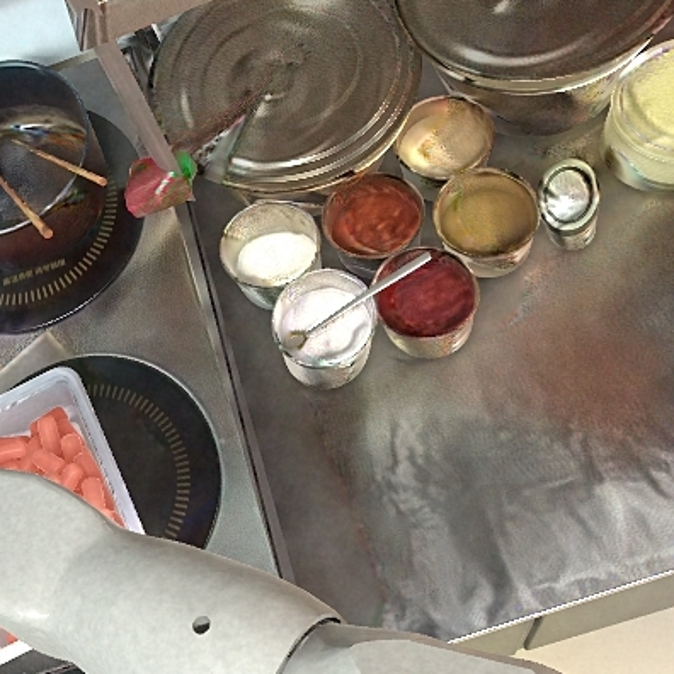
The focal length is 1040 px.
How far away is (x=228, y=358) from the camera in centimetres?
115.1

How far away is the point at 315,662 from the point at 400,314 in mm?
687

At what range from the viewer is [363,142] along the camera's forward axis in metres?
1.173

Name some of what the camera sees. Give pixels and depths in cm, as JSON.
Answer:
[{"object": "seasoning cup", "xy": [491, 234], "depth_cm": 121.2}, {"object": "chilli cup", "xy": [365, 211], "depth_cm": 124.3}, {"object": "round metal lid", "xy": [521, 14], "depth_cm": 118.5}]

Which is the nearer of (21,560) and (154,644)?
(154,644)

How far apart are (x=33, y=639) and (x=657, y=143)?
2.836 ft

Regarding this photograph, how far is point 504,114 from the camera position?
1.233 metres

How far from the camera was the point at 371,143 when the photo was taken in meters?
1.175

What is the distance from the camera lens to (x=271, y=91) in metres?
1.198

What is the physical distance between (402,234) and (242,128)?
8.64 inches

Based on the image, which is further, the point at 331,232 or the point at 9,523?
the point at 331,232

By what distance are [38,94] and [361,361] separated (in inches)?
18.46

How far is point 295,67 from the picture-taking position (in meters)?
1.202

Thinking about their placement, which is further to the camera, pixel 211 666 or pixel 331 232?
pixel 331 232

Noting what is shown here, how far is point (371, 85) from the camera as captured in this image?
3.897ft

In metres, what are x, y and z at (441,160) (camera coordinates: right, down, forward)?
(0.122, -0.206, 1.249)

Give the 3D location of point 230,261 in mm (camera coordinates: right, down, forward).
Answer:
(-126, -90, 1235)

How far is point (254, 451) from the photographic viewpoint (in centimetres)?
110.8
